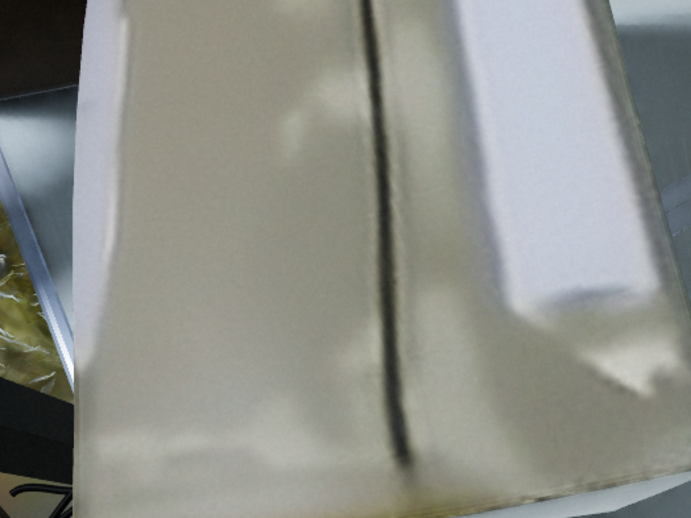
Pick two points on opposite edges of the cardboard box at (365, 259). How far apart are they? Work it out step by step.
Physical size ≈ 13.5 cm
Endpoints: (72, 259), (679, 259)
Size in pixels = 679 − 72 = 607 px
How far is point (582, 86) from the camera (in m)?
0.174
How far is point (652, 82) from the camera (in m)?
0.341
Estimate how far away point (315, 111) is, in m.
0.183
